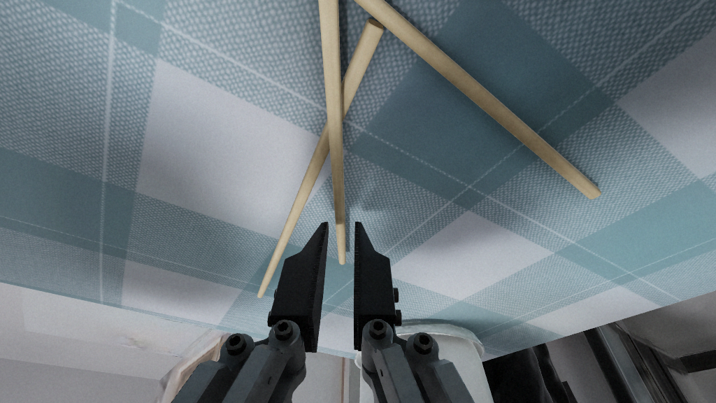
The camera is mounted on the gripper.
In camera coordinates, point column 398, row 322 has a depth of 10.8 centimeters.
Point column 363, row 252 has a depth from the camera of 12.5 centimeters.
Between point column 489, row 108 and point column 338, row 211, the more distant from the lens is point column 338, row 211.
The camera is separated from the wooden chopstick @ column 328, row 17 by 8.9 centimeters.
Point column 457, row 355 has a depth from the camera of 25.7 centimeters.
